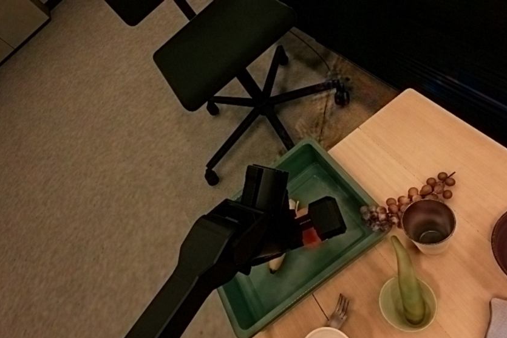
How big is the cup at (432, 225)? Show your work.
Actual size ~ 8.1 cm
Edges: (411, 203), (448, 243)
Size in pixels = sqrt((448 - 411)**2 + (243 - 203)**2) = 54 px
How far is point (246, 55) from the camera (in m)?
1.076
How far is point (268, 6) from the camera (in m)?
1.112
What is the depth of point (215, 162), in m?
1.472
